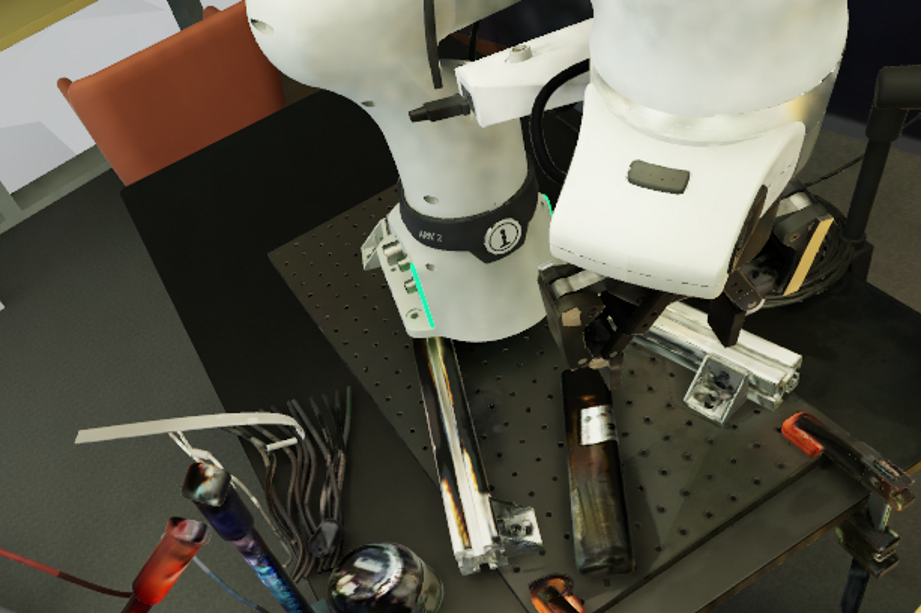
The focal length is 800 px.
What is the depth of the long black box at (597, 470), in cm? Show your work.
Physical size: about 4.4 cm
Edges: (567, 474), (621, 468)
Size in pixels = sqrt((621 - 567)^2 + (474 - 468)^2) = 54 px
Distance = focal length * physical size / size in pixels = 800 * 4.4 / 54 = 65.2 cm
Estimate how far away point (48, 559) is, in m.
1.875
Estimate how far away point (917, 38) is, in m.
1.900
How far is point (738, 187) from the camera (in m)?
0.276
